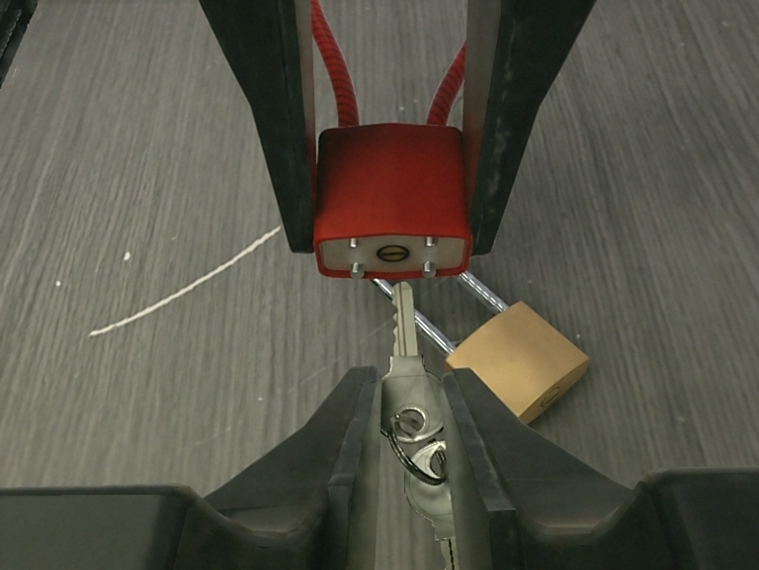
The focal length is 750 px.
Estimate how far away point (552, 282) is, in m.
0.23
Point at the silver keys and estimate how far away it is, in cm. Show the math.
Location: (422, 491)
Edge pixels: (398, 283), (421, 517)
Span in pixels = √((421 - 398)² + (517 - 283)²) = 235 px
Physical span ≈ 4.7 cm
Depth = focal length × physical span / span in pixels = 750 × 4.7 / 235 = 15.0 cm
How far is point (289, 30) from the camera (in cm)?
12.7
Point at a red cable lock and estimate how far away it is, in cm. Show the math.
Location: (402, 199)
Edge pixels: (318, 140), (463, 139)
Span in pixels = √((463 - 318)² + (140 - 139)²) = 145 px
Physical span ≈ 3.3 cm
Depth = focal length × physical span / span in pixels = 750 × 3.3 / 145 = 17.1 cm
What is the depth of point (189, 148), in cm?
28.0
